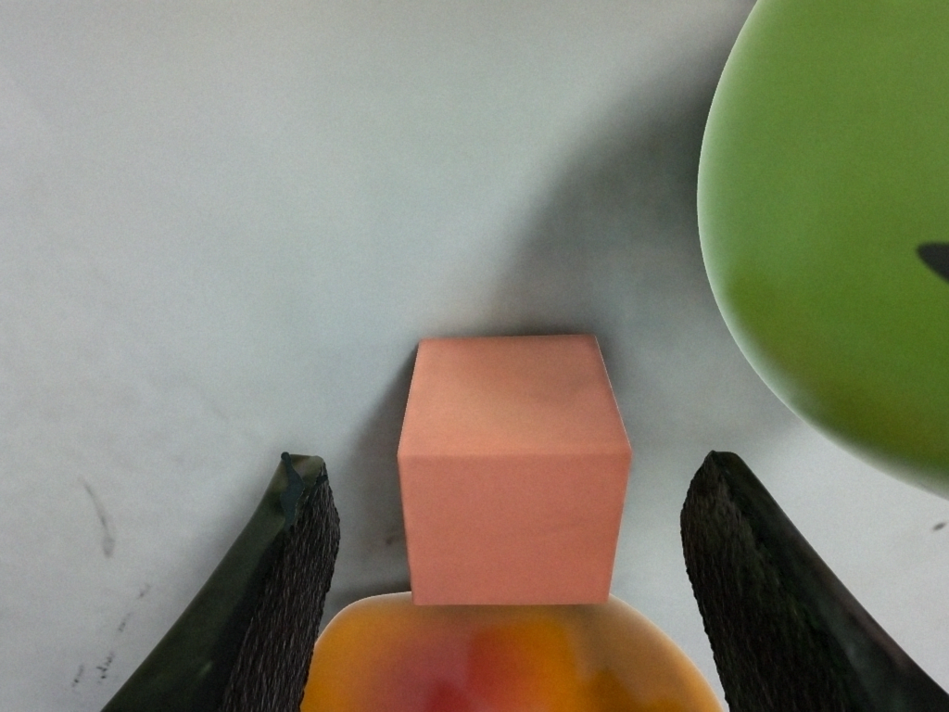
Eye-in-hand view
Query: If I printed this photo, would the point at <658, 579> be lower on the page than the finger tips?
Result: Yes.
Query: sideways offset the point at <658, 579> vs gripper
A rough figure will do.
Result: My estimate is 0.04 m to the right.
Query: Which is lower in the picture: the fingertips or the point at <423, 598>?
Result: In the picture, the point at <423, 598> appears lower than the fingertips.
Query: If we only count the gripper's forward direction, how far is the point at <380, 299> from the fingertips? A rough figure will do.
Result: 0.03 m along the approach axis.
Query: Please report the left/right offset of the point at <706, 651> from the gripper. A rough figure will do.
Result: From here, 0.06 m to the right.
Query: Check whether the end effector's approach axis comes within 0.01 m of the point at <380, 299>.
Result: no
